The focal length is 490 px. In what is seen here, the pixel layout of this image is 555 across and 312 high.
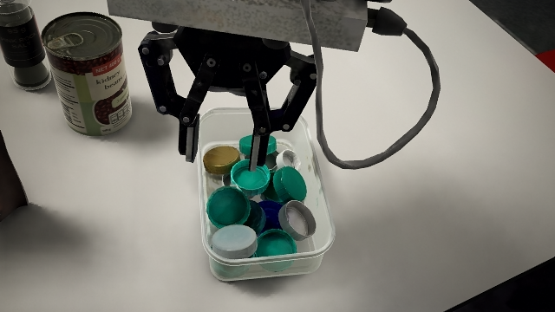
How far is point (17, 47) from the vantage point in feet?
1.725

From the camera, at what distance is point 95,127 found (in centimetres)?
53.0

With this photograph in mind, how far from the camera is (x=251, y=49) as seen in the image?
350mm

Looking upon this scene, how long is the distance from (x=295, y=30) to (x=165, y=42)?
0.139 m

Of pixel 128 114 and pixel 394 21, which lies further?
pixel 128 114

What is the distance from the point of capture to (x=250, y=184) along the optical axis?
1.659 feet

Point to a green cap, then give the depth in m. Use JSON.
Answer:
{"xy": [223, 203], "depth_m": 0.459}

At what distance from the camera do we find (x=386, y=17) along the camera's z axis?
255 mm

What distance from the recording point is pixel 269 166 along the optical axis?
1.771ft

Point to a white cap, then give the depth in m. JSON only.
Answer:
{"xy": [233, 246], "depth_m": 0.418}

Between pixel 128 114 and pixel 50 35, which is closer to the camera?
pixel 50 35

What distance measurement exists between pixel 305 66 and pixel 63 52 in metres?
0.249

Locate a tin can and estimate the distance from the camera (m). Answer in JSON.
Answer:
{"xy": [90, 56], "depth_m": 0.460}

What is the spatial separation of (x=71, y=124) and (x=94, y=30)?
0.355ft

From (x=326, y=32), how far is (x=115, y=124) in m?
0.355

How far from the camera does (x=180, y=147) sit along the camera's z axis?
0.406 m

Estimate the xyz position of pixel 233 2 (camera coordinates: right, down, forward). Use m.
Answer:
(-0.022, -0.076, 0.242)

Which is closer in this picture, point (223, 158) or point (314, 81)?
point (314, 81)

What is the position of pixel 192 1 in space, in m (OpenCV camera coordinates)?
(-0.042, -0.077, 0.244)

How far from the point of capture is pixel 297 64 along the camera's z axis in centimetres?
36.2

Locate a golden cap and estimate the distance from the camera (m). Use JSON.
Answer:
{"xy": [222, 161], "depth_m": 0.510}
